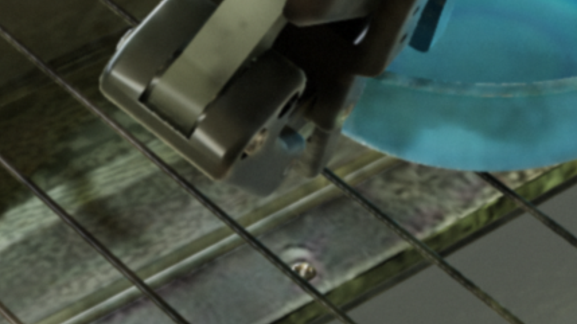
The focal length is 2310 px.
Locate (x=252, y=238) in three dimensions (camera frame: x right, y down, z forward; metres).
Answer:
(-0.008, 0.017, 0.501)

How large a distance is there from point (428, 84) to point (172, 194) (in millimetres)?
149

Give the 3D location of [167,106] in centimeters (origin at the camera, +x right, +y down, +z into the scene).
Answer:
(-2.0, -0.9, 38.3)

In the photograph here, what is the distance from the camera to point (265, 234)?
608mm

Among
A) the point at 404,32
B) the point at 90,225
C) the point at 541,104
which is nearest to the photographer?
the point at 404,32

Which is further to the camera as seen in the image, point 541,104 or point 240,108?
point 541,104

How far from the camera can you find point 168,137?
1.257 feet

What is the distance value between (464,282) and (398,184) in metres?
0.136

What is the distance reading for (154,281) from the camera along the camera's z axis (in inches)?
23.37

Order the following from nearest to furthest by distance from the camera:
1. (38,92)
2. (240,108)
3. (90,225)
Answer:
(240,108)
(90,225)
(38,92)

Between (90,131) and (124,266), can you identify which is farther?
(90,131)

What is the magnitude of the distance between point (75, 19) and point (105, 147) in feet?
0.184

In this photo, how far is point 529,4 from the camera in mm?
564

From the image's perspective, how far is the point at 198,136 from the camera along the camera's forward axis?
38.0 centimetres

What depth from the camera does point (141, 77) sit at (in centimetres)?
38.2

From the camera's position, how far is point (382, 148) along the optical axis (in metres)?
0.507

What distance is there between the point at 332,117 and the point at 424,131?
0.060 metres

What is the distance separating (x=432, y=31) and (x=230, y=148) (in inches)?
4.68

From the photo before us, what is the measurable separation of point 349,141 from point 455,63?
0.297ft

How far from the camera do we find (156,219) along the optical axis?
607mm

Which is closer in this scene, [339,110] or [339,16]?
[339,16]

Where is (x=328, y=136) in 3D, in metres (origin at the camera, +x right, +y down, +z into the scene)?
(0.008, -0.005, 0.463)

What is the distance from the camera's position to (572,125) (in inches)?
19.41
